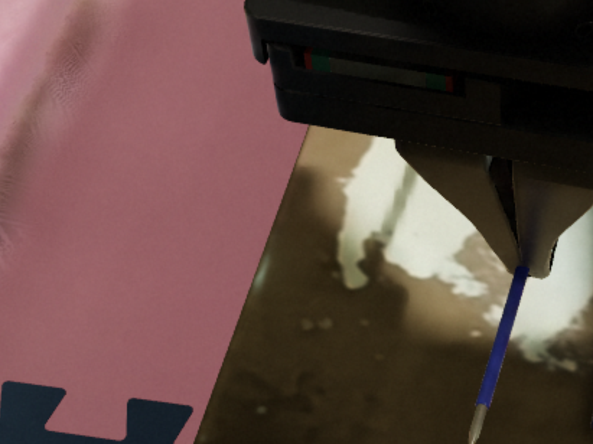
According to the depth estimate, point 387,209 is 42.2 cm from the camera.
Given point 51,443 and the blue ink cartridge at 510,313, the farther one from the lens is point 51,443.
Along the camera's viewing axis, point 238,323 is 40.3 cm out.
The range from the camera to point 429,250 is 41.2 cm.
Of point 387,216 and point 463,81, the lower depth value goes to point 463,81.
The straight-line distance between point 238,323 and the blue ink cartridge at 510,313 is 9.3 cm.
